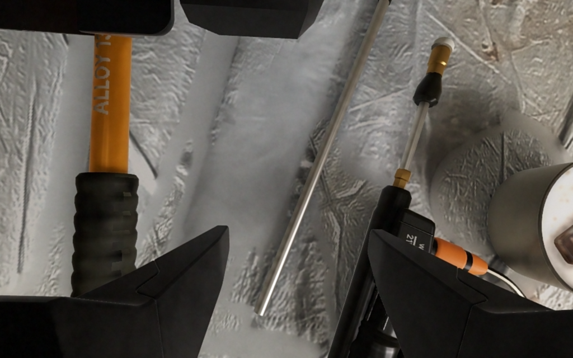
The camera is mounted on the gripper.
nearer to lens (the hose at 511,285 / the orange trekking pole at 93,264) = the orange trekking pole
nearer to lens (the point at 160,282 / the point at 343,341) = the point at 160,282
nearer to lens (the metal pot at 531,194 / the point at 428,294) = the point at 428,294
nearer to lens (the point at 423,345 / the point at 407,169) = the point at 423,345
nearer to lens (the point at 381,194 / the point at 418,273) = the point at 418,273
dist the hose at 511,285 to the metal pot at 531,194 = 0.09 m
